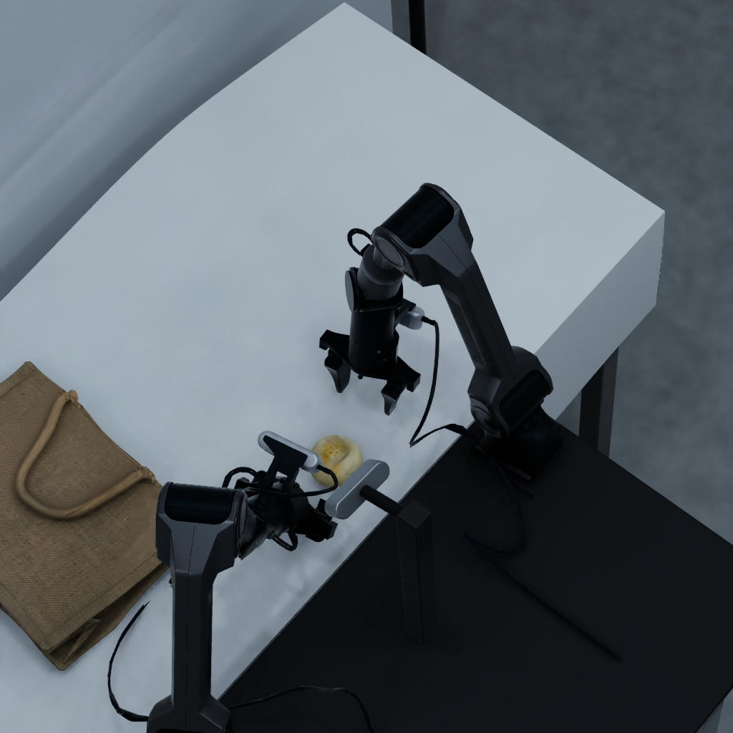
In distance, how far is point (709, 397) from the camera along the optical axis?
4.180 meters

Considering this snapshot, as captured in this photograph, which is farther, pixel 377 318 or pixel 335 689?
pixel 377 318

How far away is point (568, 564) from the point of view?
3.113 metres

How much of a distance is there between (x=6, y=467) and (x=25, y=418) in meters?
0.077

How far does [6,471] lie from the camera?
3.280m

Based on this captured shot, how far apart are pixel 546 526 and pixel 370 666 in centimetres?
29.4

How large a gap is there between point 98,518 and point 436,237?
0.662 metres

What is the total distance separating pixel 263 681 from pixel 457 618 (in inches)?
10.07

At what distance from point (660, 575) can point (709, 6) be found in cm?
177.9

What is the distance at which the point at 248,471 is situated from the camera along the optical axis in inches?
118.71

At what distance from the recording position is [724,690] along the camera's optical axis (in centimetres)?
302.0

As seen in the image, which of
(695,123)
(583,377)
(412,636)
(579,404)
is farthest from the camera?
(695,123)

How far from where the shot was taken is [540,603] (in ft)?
10.133

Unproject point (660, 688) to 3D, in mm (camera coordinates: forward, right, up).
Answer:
(3025, 363, -397)

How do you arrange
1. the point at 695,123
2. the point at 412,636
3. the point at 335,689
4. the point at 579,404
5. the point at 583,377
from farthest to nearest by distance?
the point at 695,123
the point at 579,404
the point at 583,377
the point at 412,636
the point at 335,689

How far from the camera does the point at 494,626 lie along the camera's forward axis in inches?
121.09

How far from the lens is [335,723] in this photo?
118.99 inches

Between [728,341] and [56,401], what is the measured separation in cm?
139.7

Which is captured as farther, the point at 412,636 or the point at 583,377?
the point at 583,377

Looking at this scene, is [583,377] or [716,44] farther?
[716,44]

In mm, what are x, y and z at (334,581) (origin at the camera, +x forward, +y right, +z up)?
(3116, -41, -274)

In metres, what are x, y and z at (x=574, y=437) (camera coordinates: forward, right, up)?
(3.201, 0.272, -0.092)

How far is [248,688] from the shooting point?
10.006 ft
